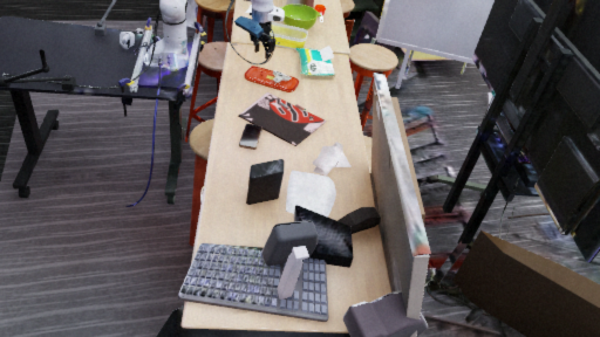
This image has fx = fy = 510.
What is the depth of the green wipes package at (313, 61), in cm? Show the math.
True size ≈ 15.0 cm
Edges: (300, 63), (331, 60)
Size in pixels = sqrt((331 - 300)^2 + (63 - 60)^2) = 31 px
Depth = focal length * true size / size in pixels = 510 * 15.0 / 31 = 246.8 cm
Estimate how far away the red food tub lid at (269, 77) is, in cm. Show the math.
True size ≈ 24.2 cm
Edges: (246, 71), (297, 86)
Size in pixels = sqrt((297 - 246)^2 + (86 - 71)^2) = 53 px
Depth = focal length * true size / size in pixels = 510 * 24.2 / 53 = 232.9 cm
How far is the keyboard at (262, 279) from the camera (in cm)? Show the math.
True size ≈ 39.9 cm
Edges: (189, 269), (326, 289)
Size in pixels = sqrt((326 - 189)^2 + (289 - 269)^2) = 138 px
Depth = focal length * true size / size in pixels = 510 * 39.9 / 138 = 147.5 cm
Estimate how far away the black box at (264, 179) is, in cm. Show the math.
True size ≈ 14.4 cm
Edges: (262, 202), (267, 161)
Size in pixels = sqrt((267 - 262)^2 + (202 - 161)^2) = 41 px
Depth = focal length * true size / size in pixels = 510 * 14.4 / 41 = 179.1 cm
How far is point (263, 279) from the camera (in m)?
1.479
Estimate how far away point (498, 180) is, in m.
2.485
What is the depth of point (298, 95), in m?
2.228
